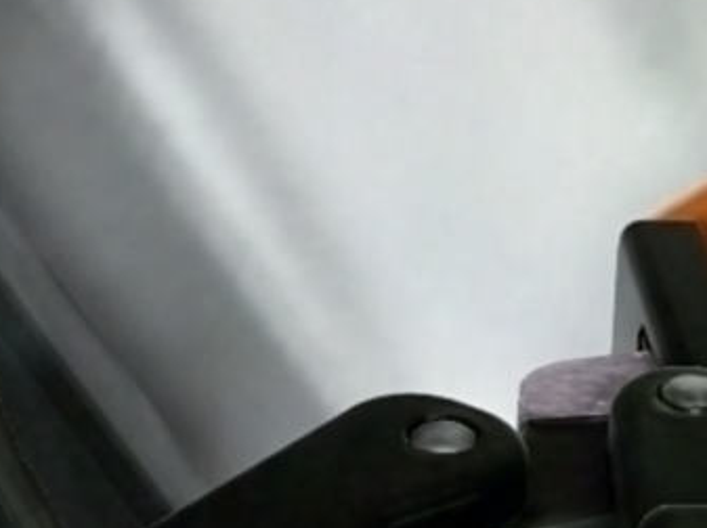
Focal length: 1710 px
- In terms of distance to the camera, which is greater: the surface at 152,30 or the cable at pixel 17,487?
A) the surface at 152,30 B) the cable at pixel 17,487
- A)
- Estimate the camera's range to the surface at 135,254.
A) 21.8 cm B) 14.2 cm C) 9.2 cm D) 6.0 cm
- A)
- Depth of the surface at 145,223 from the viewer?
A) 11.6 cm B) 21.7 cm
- B)
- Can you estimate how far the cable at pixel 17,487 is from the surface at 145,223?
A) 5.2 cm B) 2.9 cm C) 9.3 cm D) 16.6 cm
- A)
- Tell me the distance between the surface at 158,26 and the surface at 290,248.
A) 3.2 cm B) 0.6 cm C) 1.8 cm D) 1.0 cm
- A)
